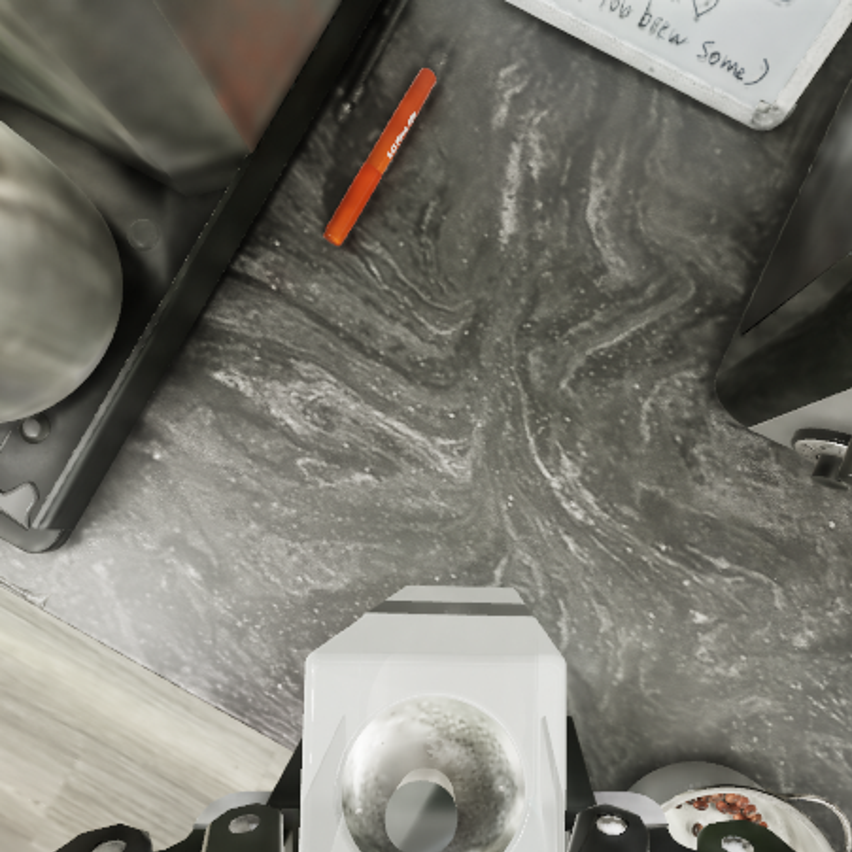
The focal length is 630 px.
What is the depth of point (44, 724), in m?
1.22
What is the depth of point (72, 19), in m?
0.25
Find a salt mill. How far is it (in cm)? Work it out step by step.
Location: (495, 681)
Edge pixels: (302, 756), (564, 756)
Size in the image = 564 - 302 = 262 px
Actual size ≈ 4.5 cm
Distance = focal length * actual size / size in the image = 630 * 4.5 / 262 = 10.8 cm
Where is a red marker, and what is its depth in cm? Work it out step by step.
Location: (414, 97)
Edge pixels: (374, 167), (430, 71)
Size in the image = sqrt((430 - 374)^2 + (167 - 71)^2) = 111 px
Actual size ≈ 7.2 cm
Distance = focal length * actual size / size in the image = 630 * 7.2 / 111 = 40.9 cm
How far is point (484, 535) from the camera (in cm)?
38.6
